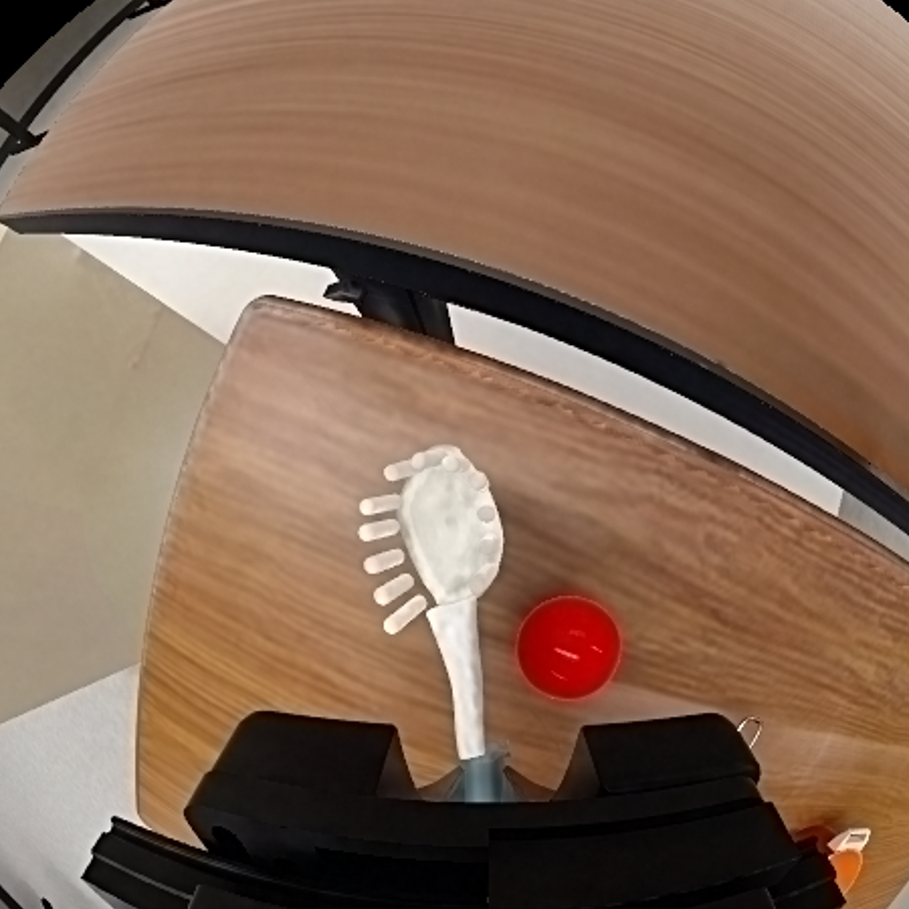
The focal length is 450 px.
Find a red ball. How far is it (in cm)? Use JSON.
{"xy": [574, 643], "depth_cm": 16.7}
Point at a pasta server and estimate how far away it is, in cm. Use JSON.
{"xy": [463, 536], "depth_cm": 13.8}
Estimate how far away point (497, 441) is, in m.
0.21
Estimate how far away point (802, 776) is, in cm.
21.3
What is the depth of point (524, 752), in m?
0.21
